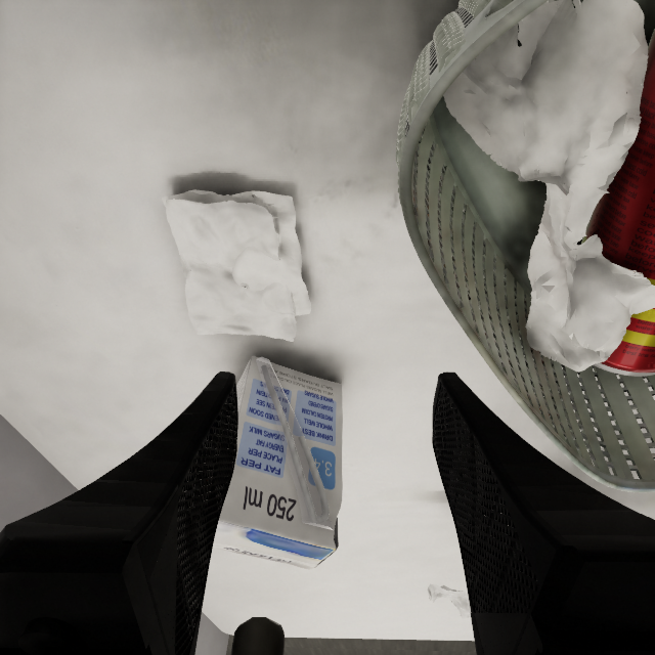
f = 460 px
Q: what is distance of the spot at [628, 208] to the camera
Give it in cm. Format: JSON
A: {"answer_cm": 16.5}
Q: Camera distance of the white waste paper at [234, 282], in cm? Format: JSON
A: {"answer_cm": 23.9}
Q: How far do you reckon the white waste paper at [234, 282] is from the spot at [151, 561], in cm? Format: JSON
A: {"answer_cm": 18.0}
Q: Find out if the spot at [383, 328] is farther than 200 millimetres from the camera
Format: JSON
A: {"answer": true}
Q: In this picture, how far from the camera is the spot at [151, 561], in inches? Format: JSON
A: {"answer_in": 2.8}
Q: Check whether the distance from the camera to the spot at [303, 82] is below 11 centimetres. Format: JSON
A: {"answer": false}
